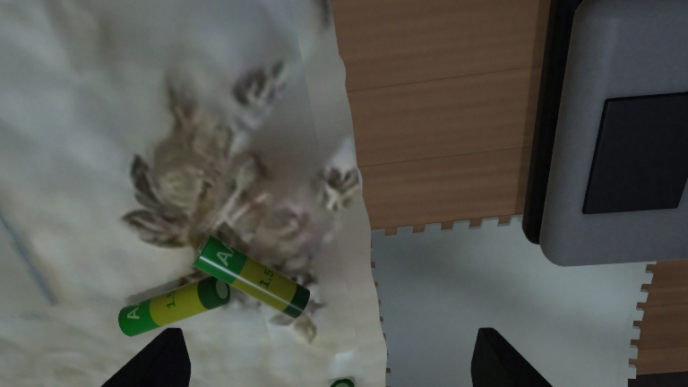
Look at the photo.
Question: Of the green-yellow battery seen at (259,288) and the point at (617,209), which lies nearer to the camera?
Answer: green-yellow battery seen at (259,288)

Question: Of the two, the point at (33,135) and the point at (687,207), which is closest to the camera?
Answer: point at (33,135)

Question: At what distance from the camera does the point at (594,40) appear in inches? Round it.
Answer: 25

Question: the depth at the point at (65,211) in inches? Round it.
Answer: 8

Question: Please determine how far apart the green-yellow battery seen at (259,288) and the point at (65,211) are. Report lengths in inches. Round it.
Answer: 3

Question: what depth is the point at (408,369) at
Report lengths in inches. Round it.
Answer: 49

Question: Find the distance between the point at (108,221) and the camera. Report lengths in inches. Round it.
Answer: 8

